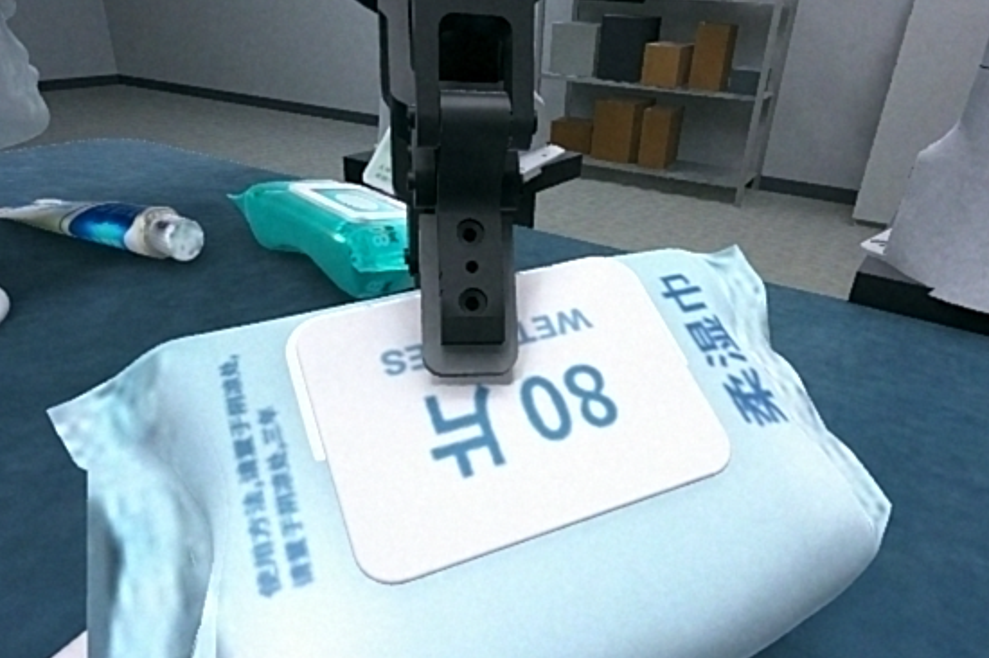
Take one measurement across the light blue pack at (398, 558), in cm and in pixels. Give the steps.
Physical size ~ 19.3 cm
Edge pixels: (86, 622), (861, 464)
Apparent size = sqrt((861 - 86)**2 + (622 - 464)**2) = 791 px
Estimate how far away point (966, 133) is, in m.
0.468
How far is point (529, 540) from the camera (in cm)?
15.0
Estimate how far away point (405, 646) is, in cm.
13.5
